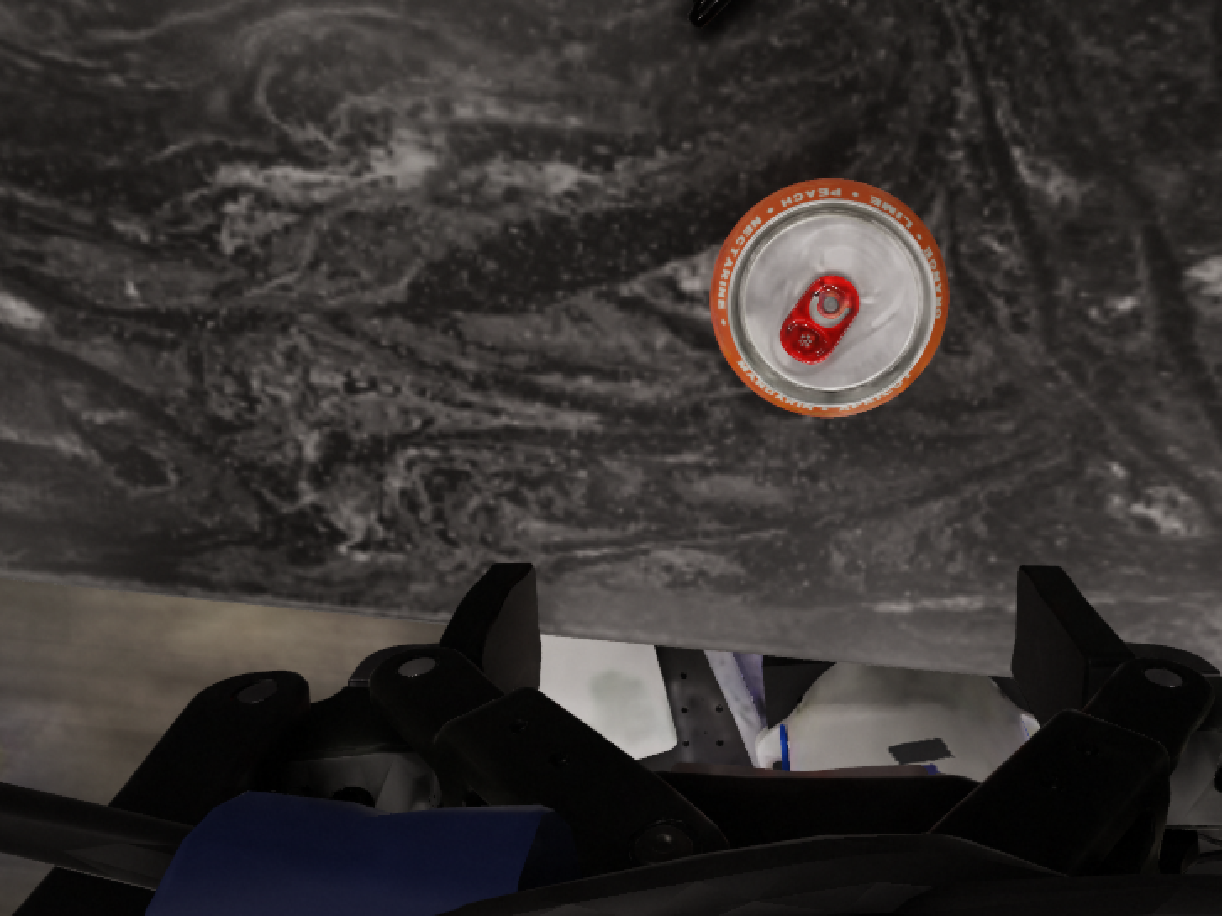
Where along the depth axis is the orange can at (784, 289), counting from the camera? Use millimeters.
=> approximately 253 mm
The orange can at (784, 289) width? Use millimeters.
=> approximately 65 mm
